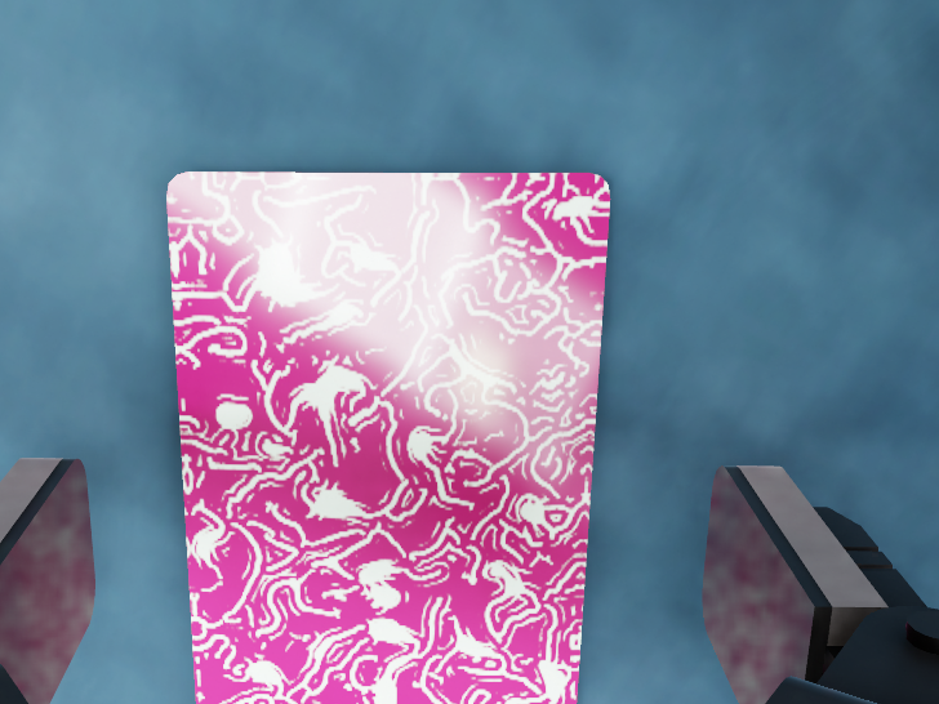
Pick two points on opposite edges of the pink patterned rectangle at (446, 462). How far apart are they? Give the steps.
Actual size: about 5.6 cm
Edges: (182, 462), (591, 463)
Size in pixels = sqrt((591 - 182)^2 + (463 - 462)^2) = 409 px
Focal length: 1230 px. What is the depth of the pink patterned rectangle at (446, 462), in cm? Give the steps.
Depth = focal length * actual size / size in pixels = 1230 * 5.6 / 409 = 16.8 cm
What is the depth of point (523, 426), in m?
0.165
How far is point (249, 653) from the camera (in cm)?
17.9
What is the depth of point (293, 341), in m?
0.162
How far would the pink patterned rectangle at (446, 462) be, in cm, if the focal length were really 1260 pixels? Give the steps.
Depth = focal length * actual size / size in pixels = 1260 * 5.6 / 409 = 17.3 cm
